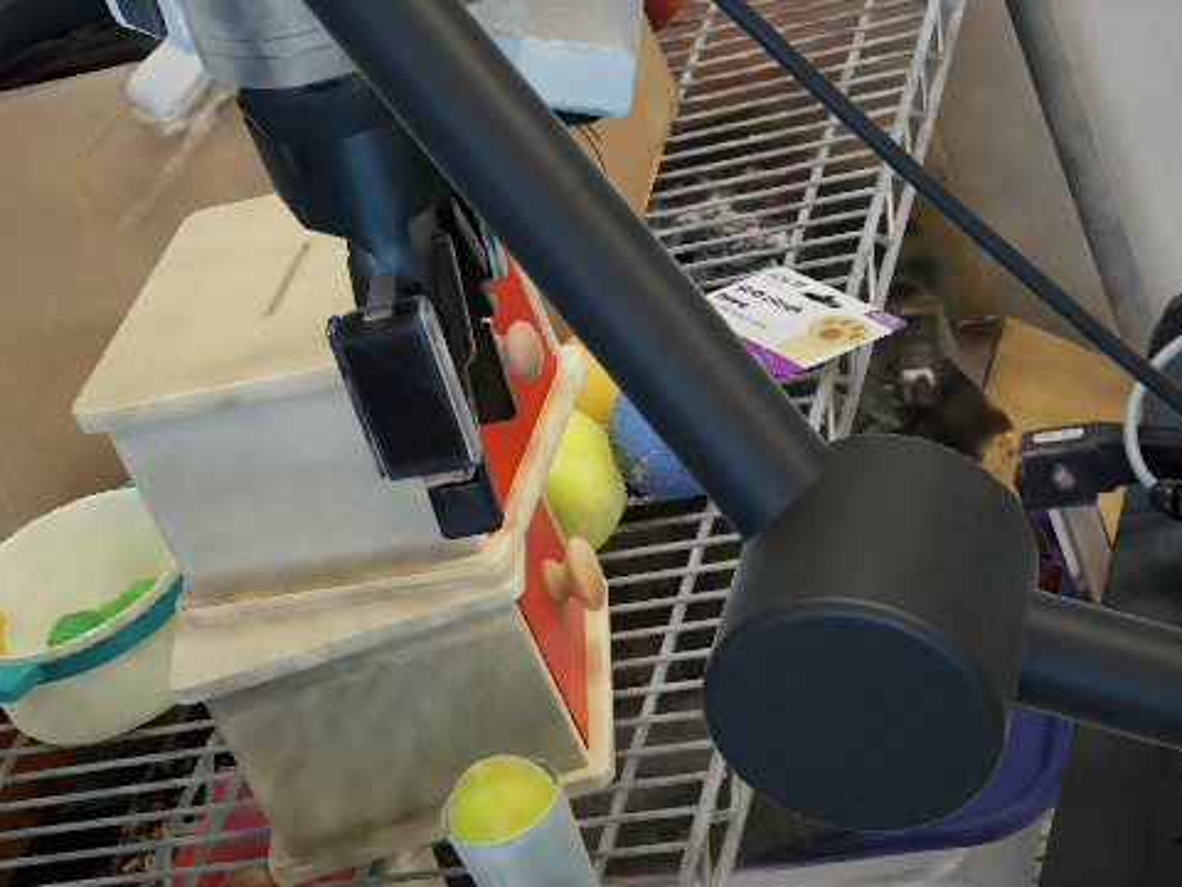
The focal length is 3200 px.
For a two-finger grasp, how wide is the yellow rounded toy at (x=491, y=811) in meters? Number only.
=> 0.04
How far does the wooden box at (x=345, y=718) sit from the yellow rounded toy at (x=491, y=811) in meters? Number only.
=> 0.12
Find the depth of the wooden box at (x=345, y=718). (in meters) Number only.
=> 1.29
